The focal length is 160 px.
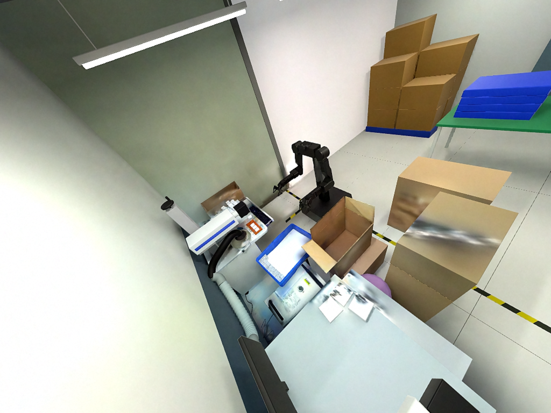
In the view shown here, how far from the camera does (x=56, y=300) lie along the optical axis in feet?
1.384

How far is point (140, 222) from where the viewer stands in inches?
43.84

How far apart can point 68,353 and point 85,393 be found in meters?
0.095

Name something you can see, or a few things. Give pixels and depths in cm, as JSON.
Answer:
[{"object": "large carton", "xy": [345, 226], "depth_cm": 186.0}, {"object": "blue tray", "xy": [289, 257], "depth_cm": 178.6}]

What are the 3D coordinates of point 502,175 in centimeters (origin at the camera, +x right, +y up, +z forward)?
(183.8, 25.1, 133.6)

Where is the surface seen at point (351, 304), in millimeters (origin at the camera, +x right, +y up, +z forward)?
(497, -638, 1076)

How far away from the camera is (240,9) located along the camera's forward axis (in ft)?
4.234

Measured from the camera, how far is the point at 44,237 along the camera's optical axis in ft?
1.650

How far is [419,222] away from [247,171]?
2.246 metres

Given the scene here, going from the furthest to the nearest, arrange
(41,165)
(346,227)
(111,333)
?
(346,227) → (41,165) → (111,333)

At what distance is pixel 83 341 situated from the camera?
41.1 cm

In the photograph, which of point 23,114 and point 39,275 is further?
point 23,114

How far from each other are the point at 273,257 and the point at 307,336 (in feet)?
2.805

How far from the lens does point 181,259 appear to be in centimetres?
127.6

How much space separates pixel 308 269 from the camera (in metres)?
1.646

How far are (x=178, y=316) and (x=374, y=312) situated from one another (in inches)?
44.63

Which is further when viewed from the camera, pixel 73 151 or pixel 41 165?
pixel 73 151

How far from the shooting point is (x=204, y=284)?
52.49 inches
